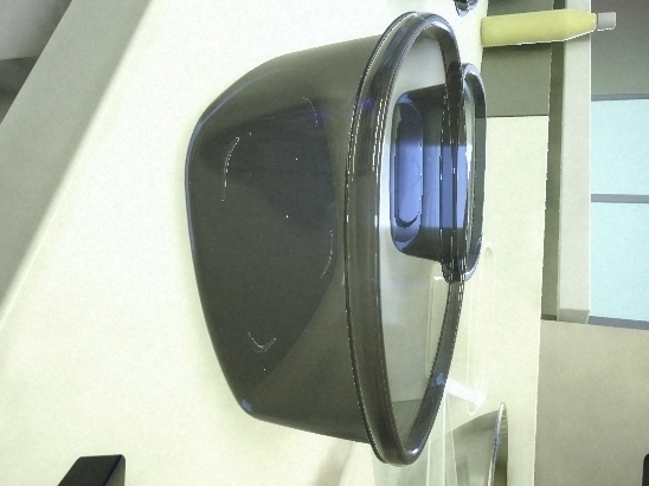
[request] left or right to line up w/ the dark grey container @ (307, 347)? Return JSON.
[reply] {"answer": "left"}
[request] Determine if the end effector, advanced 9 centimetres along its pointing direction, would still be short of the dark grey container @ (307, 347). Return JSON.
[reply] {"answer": false}
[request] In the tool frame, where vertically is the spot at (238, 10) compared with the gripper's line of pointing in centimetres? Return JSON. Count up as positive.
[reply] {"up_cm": 12}
